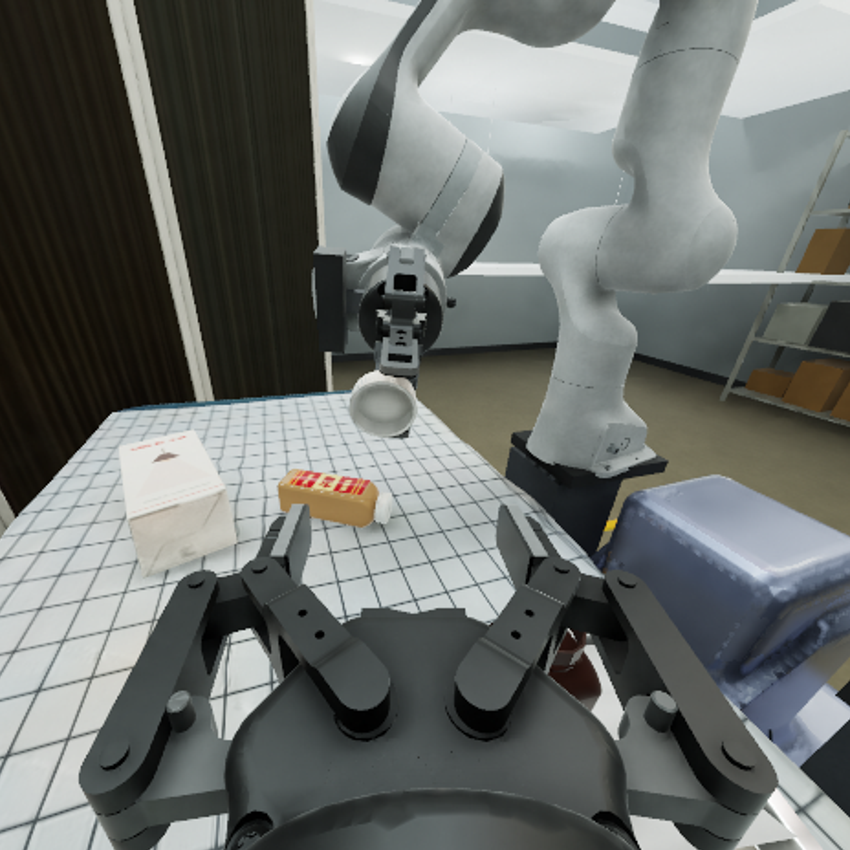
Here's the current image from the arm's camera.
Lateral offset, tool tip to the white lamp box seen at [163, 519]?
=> 25.4 cm left.
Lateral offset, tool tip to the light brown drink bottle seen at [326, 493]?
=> 8.8 cm left.
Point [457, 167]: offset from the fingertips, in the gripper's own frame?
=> 5.6 cm right, 19.9 cm up, 25.6 cm forward.
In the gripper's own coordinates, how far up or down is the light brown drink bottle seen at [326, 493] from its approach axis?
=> 15.7 cm down.
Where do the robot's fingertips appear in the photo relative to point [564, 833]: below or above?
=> Above.
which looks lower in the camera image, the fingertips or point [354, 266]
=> The fingertips.
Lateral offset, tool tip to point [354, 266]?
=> 3.7 cm left.
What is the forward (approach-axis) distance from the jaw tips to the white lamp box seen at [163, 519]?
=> About 19.8 cm.
